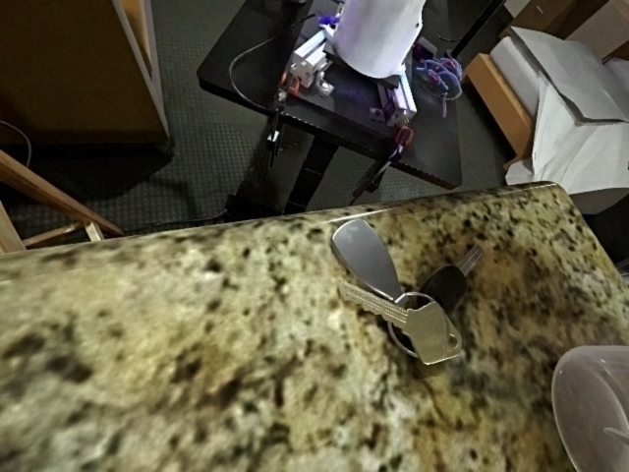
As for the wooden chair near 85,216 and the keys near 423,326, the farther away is the wooden chair.
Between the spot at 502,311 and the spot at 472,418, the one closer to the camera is the spot at 472,418.
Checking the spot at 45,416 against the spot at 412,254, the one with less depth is the spot at 45,416.
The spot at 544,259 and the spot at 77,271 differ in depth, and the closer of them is the spot at 77,271.
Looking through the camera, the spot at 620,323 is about 14.7 centimeters away.
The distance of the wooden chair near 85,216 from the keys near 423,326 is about 94.9 centimeters.
